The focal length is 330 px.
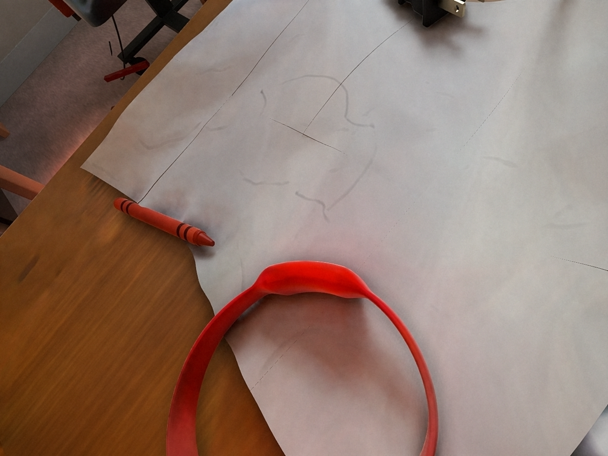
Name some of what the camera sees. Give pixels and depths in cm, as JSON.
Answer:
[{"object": "red crayon", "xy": [164, 224], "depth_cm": 17.5}, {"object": "red band", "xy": [275, 277], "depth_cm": 11.3}]

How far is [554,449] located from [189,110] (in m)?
0.23

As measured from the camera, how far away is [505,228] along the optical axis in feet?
0.35

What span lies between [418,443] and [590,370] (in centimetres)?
5.0

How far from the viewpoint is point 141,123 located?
0.715 feet

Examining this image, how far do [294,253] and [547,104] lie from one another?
0.352 ft

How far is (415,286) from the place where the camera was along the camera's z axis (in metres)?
0.12

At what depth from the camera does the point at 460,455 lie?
89 mm

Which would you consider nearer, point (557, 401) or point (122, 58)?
point (557, 401)

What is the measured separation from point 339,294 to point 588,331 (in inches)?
2.50

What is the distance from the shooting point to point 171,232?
6.80 inches

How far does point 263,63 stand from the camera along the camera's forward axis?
19.8 cm

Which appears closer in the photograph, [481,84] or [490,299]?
[490,299]

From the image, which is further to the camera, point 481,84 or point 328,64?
point 328,64

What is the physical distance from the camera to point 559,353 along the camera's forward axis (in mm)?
81

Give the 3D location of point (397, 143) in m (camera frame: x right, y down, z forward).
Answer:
(0.040, -0.036, 0.141)

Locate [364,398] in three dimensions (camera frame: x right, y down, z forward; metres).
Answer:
(0.020, 0.056, 0.109)

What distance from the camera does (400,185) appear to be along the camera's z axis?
0.13m
